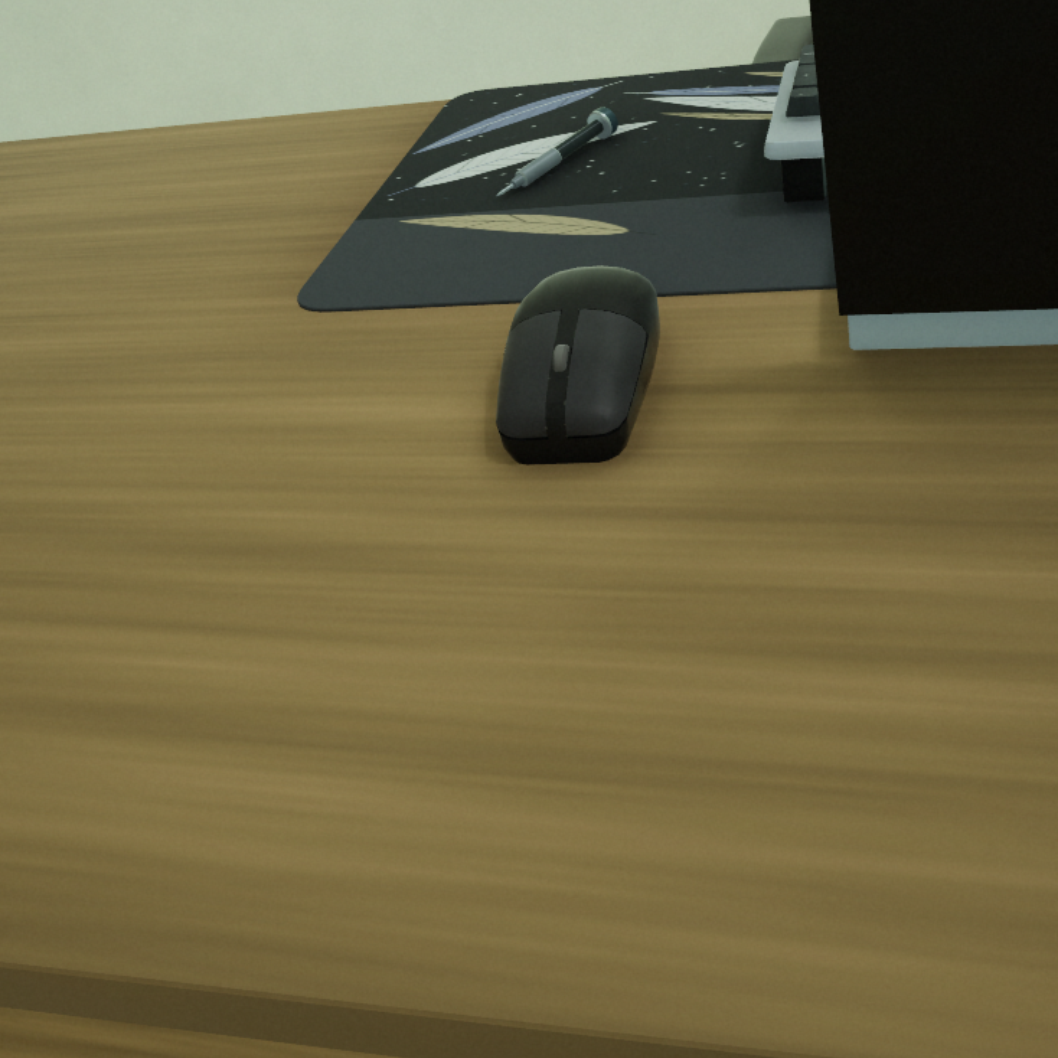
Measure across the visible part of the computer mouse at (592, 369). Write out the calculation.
Physical size ≈ 6.0 cm
Endpoints: (503, 354), (649, 379)
Size in the image = √((649 - 503)² + (379 - 354)²) = 148 px
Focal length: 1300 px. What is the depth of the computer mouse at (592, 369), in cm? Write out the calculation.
Distance from the camera = focal length × physical size / size in the image = 1300 × 6.0 / 148 = 52.7 cm
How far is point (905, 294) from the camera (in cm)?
48.6
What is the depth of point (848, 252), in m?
0.47
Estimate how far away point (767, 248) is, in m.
0.61
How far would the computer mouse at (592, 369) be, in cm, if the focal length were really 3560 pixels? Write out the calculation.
Distance from the camera = focal length × physical size / size in the image = 3560 × 6.0 / 148 = 144.3 cm
